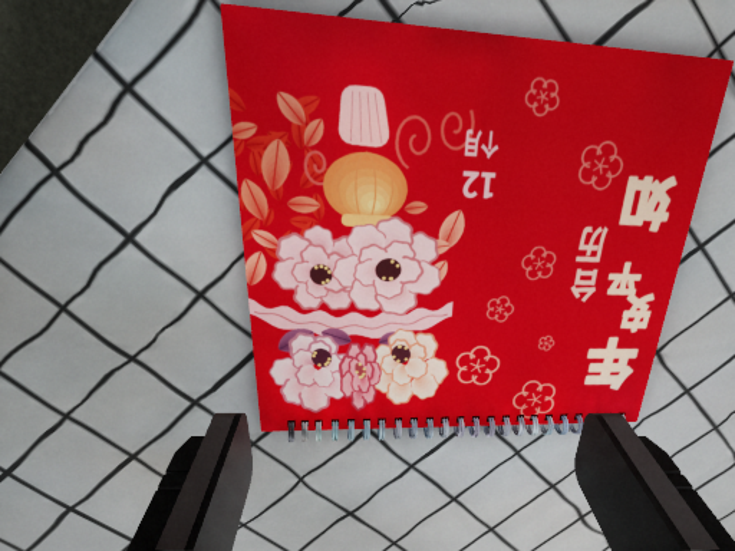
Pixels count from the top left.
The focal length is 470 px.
Prompt: Which sits in front relative to the camera, pixel (36,9) or pixel (365,269)? Answer in JSON.
Response: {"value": "pixel (365,269)"}

Prompt: depth of pixel (320,19)
Measure in mm. Answer in JSON.
Response: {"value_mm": 171}

Prompt: Which is closer: pixel (82,530), pixel (116,302)? Answer in JSON.
Response: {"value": "pixel (116,302)"}

Prompt: Who's farther from the camera here, pixel (419,12) or pixel (50,491)? Answer in JSON.
Response: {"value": "pixel (50,491)"}

Prompt: How far is the spiral-bound calendar at (376,303) from where the picture was taken? Measure in mm. Answer in JSON.
Response: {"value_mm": 216}

Prompt: How far do you reckon the spiral-bound calendar at (376,303) is from pixel (82,530)? Measure in mm. Answer in JSON.
Response: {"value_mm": 211}

